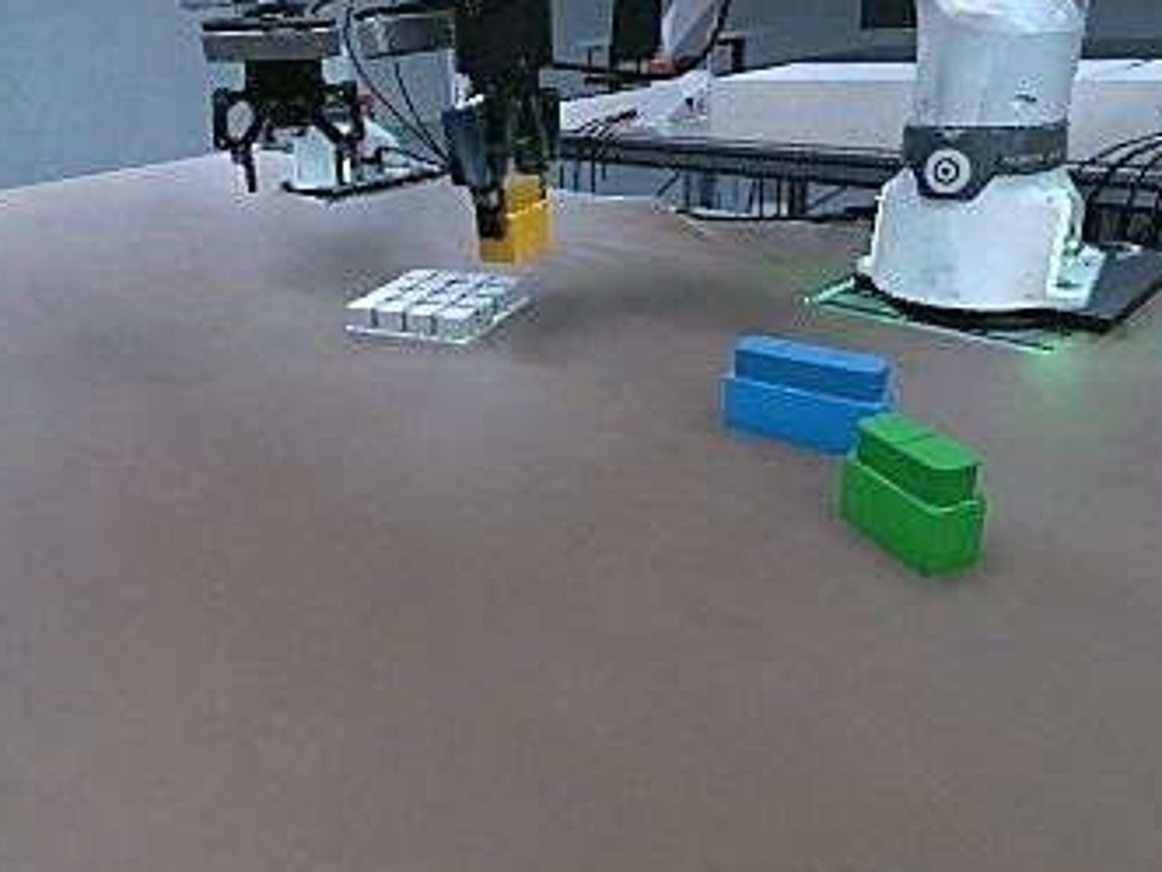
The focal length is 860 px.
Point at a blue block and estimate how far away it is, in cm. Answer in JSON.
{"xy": [831, 390], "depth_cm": 51.5}
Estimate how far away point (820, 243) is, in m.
0.96
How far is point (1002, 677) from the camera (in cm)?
35.0
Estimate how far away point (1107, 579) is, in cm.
40.1
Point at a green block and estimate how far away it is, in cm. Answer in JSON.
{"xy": [932, 488], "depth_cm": 39.9}
